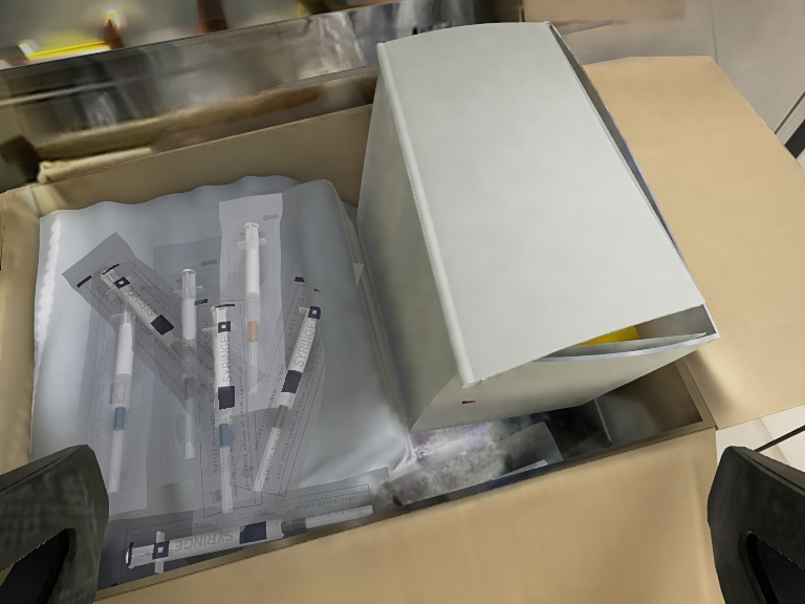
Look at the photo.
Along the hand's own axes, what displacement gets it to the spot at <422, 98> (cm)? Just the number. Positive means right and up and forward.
+1.1, +4.0, +25.3
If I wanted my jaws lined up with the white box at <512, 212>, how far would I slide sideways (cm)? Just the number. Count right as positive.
+5.1
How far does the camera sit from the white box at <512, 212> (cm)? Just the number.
24.9
